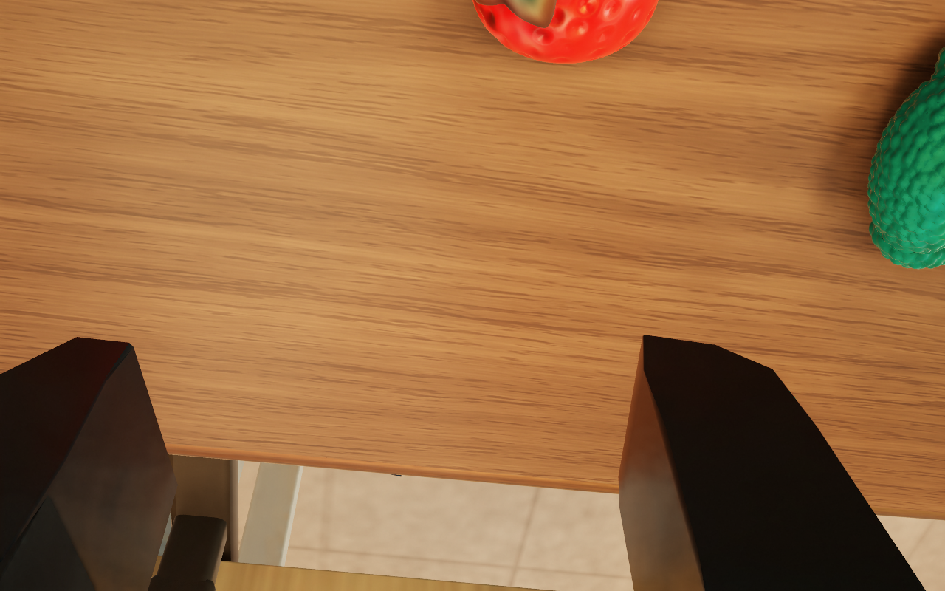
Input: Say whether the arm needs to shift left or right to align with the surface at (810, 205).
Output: Right.
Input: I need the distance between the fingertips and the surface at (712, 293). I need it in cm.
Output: Around 16.9 centimetres.
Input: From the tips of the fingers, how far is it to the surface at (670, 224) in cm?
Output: Around 15.3 centimetres.
